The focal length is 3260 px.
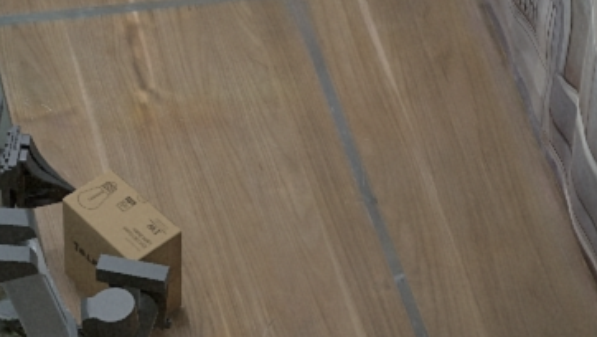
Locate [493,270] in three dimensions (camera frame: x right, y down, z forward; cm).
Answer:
(27.3, 14.2, 454.9)

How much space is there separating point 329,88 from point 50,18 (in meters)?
0.43

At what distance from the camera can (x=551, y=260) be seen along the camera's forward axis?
14.989 ft

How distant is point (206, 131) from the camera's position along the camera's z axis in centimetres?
471.0

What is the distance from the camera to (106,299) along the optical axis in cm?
413.5

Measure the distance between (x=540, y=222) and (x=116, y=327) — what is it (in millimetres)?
771

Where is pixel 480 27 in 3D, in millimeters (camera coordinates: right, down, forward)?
(274, -212, 4898)

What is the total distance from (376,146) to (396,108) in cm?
8.6

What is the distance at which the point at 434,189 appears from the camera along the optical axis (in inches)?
183.21

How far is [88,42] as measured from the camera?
4.83 m

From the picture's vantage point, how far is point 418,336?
445.5 centimetres

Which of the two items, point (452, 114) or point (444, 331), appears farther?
point (452, 114)

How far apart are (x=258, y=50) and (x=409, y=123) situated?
0.26 metres

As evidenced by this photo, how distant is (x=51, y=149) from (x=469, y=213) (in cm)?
60.4

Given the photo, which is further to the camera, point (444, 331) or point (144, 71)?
point (144, 71)

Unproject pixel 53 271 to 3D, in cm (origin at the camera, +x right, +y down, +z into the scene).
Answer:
(-33.8, 14.2, 450.0)

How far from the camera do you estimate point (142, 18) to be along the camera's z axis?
486.9 centimetres

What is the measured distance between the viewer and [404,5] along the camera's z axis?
4922 millimetres

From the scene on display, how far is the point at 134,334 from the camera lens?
4.16 m

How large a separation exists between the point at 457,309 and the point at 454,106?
1.315 feet
